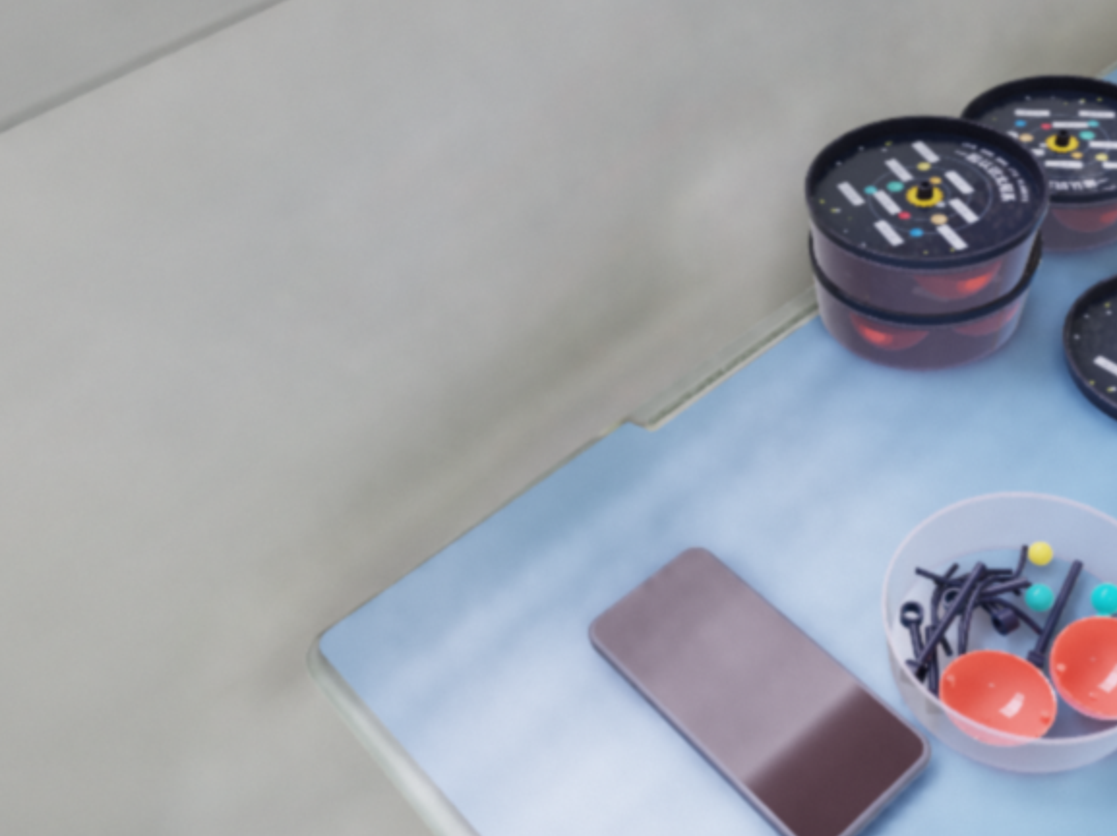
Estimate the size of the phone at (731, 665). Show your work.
Physical span ≈ 15.5 cm
Opposite edges: (644, 578), (878, 812)
Apparent span = sqrt((878 - 644)^2 + (812 - 578)^2) = 331 px
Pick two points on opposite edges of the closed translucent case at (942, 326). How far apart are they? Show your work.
Physical span ≈ 10.6 cm
Opposite edges: (823, 322), (1014, 330)
Apparent span = sqrt((1014 - 823)^2 + (330 - 322)^2) = 191 px
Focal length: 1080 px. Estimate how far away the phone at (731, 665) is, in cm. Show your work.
Depth = focal length * physical span / apparent span = 1080 * 15.5 / 331 = 50.6 cm
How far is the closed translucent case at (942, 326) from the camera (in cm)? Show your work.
Depth = focal length * physical span / apparent span = 1080 * 10.6 / 191 = 59.9 cm
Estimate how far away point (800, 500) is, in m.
0.550
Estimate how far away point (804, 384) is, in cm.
60.1
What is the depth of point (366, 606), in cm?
53.1
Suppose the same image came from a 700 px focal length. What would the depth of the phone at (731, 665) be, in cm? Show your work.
Depth = focal length * physical span / apparent span = 700 * 15.5 / 331 = 32.8 cm
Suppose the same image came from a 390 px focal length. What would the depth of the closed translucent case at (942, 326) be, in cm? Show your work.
Depth = focal length * physical span / apparent span = 390 * 10.6 / 191 = 21.6 cm
